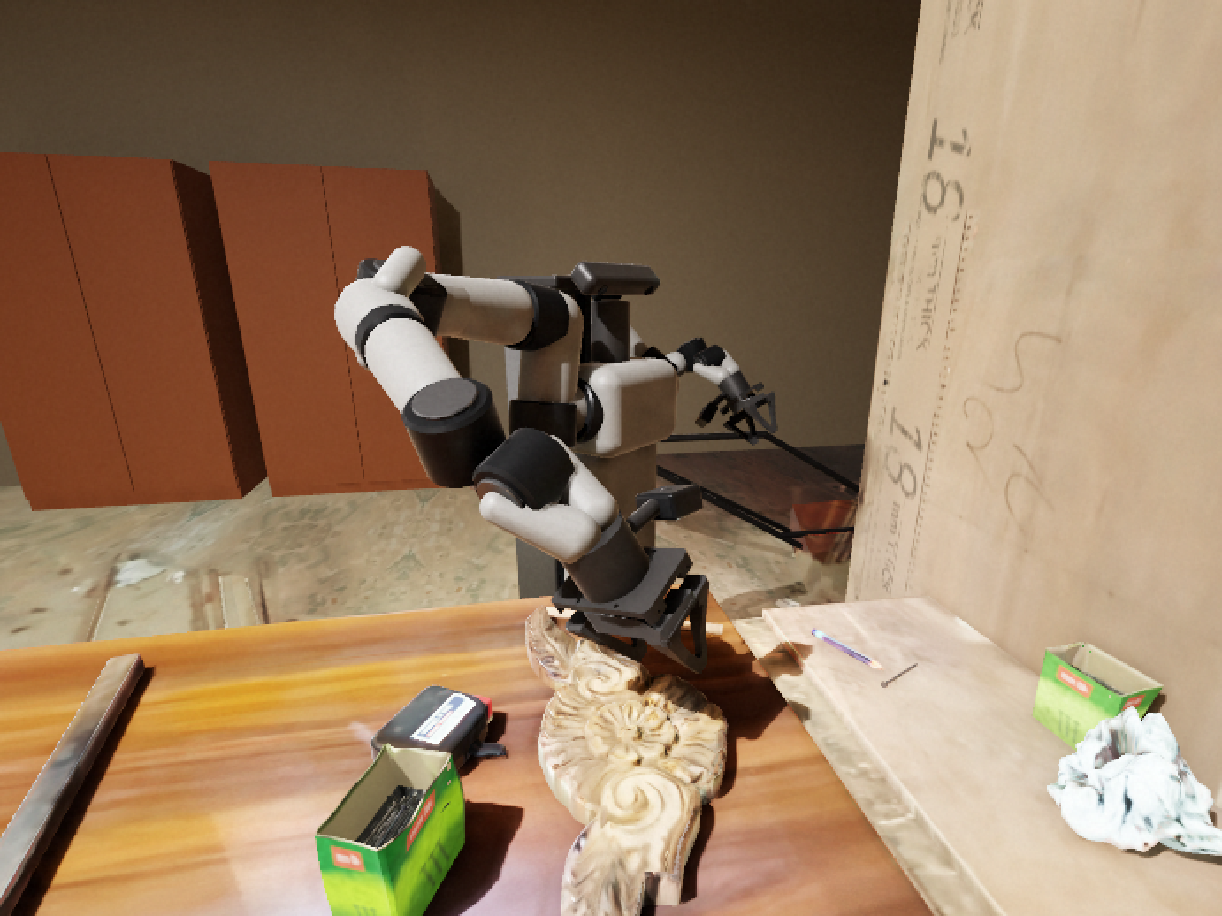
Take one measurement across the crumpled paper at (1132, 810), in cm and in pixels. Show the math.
Real size ~ 8.9 cm
Edges: (1087, 839), (1191, 774)
Apparent size = sqrt((1191 - 1087)**2 + (839 - 774)**2) = 123 px
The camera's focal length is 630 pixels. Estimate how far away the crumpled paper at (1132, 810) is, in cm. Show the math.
Depth = focal length * real size / apparent size = 630 * 8.9 / 123 = 45.6 cm
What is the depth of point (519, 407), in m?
0.86
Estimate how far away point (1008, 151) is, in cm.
67.4
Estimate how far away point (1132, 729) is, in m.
0.49
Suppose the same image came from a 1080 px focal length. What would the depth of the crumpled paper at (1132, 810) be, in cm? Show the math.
Depth = focal length * real size / apparent size = 1080 * 8.9 / 123 = 78.1 cm
